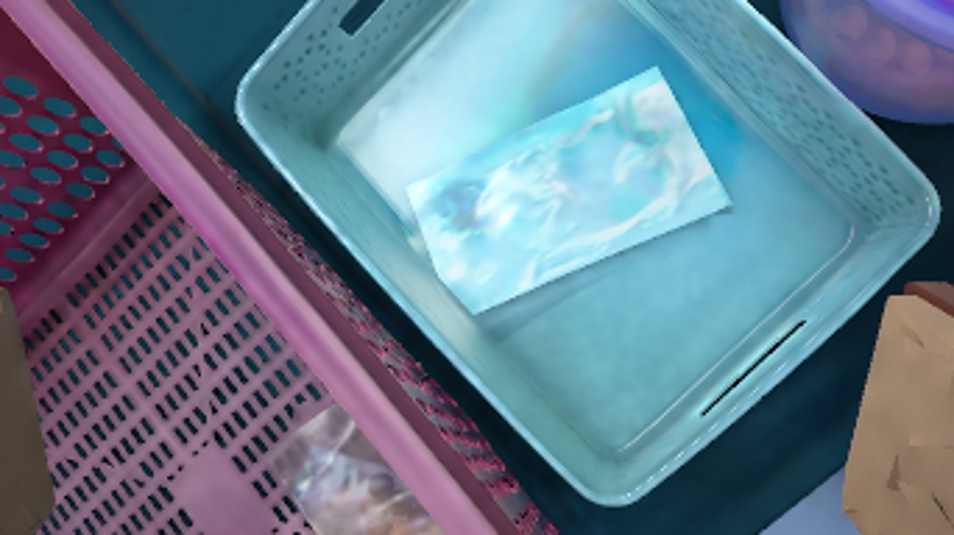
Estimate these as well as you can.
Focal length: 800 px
Tell me how far the end effector's fingertips are from the large magenta basket located at (302, 313). (in millimetres) Tell me briefly.
Distance is 166 millimeters.

How far must I translate sideways so my jaws align with the pale cyan bag located at (609, 160), in millimetres? Tell me briefly.
Roughly 91 millimeters right for the pale cyan bag located at (609, 160).

Tell me the distance from the viewpoint to the pale cyan bag located at (609, 160). (in millimetres) Tell me briefly.
That's 479 millimeters.

